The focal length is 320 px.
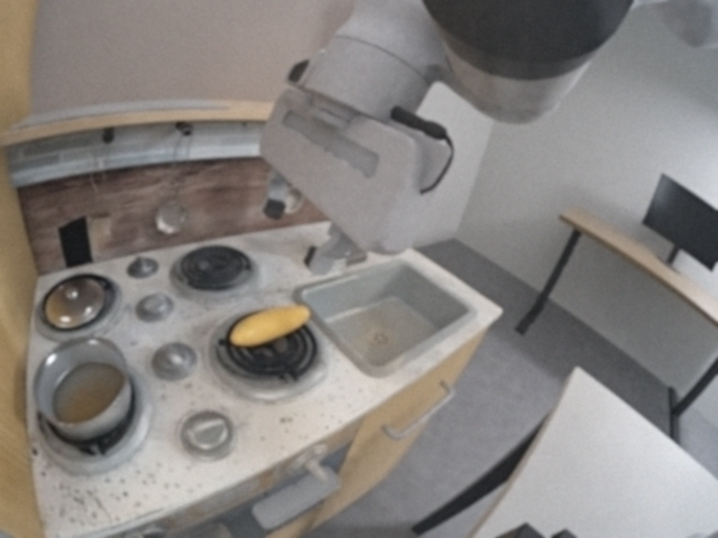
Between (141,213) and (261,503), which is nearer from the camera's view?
(261,503)

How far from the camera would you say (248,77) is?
1.587 feet

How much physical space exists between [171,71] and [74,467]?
1.776ft

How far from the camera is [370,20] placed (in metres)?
0.174

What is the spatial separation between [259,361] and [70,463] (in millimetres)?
207

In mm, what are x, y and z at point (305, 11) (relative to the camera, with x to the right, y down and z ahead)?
(-101, -490, 466)

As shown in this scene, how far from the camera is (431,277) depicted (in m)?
0.528

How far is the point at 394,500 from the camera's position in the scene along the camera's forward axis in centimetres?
80.0

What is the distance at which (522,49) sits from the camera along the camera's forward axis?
9.7cm

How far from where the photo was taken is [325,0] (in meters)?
0.472

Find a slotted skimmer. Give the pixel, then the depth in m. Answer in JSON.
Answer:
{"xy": [166, 215], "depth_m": 0.390}

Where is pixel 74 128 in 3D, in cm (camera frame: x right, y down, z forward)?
(-31.2, -15.5, 22.8)

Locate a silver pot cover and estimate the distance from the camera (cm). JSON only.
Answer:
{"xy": [67, 309], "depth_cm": 25.1}

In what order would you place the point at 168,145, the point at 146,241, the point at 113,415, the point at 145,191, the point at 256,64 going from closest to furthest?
the point at 113,415 < the point at 168,145 < the point at 145,191 < the point at 146,241 < the point at 256,64

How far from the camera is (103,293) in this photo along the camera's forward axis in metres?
0.297

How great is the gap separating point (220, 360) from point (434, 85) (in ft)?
5.903

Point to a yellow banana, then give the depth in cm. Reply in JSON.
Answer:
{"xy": [245, 335], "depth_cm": 28.1}

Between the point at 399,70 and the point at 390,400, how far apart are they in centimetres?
33.6

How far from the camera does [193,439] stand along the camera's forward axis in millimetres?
206

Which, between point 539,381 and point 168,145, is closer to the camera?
point 168,145
